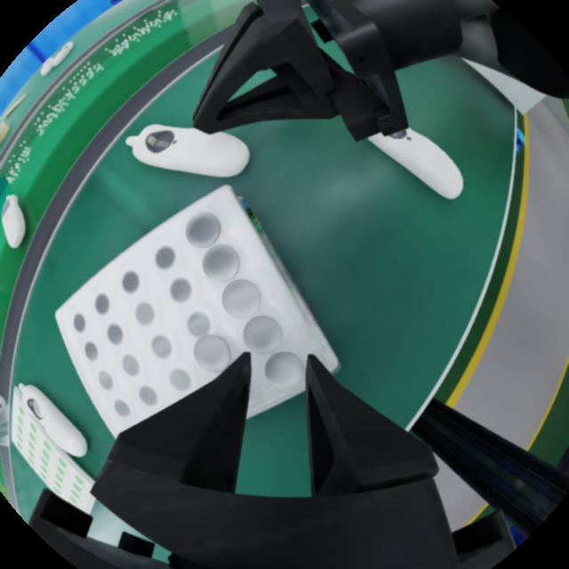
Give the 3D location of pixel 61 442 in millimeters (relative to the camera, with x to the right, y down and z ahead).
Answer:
(-206, 146, 120)

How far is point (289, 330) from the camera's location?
122 mm

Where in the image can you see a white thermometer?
(425, 154)

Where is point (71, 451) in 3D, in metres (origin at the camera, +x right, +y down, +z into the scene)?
(-0.196, 0.154, 0.122)

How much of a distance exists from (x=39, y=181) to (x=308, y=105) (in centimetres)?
34.0

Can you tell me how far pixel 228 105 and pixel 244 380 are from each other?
14.8 cm

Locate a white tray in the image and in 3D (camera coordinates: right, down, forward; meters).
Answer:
[164, 287], at (-0.066, 0.002, 0.122)

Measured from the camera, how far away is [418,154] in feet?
0.46

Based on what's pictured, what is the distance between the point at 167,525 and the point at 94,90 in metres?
0.44

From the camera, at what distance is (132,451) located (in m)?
0.03

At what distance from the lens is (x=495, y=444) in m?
0.23

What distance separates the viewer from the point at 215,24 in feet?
0.65

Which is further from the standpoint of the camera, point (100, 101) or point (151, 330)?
point (100, 101)

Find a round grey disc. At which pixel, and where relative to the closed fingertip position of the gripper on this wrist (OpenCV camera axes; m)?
(216, 356), offset (-0.032, -0.001, 0.005)

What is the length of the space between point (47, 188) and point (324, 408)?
35.1 cm

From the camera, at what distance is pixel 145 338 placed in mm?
120

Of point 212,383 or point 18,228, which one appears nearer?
point 212,383

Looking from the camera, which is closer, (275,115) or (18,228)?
(275,115)

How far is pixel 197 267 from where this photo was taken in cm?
12.3

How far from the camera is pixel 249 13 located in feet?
0.19
